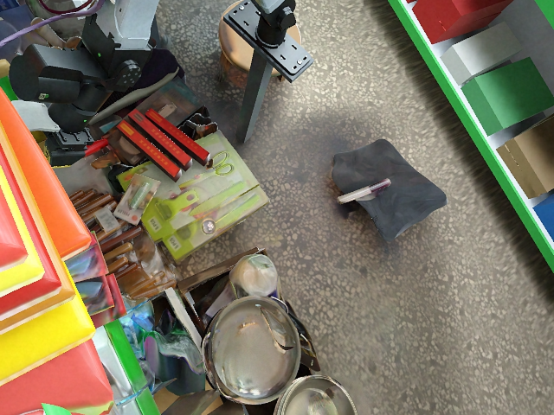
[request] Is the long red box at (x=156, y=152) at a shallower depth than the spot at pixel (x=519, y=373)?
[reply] Yes
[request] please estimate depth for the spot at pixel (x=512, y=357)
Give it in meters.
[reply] 1.29 m
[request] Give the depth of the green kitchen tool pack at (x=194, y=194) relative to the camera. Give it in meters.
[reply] 0.94 m
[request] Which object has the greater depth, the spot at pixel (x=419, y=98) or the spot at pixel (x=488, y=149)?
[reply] The spot at pixel (x=419, y=98)
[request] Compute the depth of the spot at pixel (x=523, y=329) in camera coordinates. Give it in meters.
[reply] 1.33 m
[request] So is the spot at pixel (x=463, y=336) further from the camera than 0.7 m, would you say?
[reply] Yes
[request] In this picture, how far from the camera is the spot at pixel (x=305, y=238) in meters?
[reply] 1.22 m
